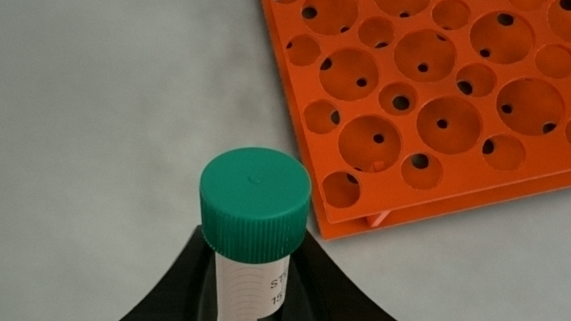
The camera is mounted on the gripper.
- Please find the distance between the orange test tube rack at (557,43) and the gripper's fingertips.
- roughly 190 millimetres
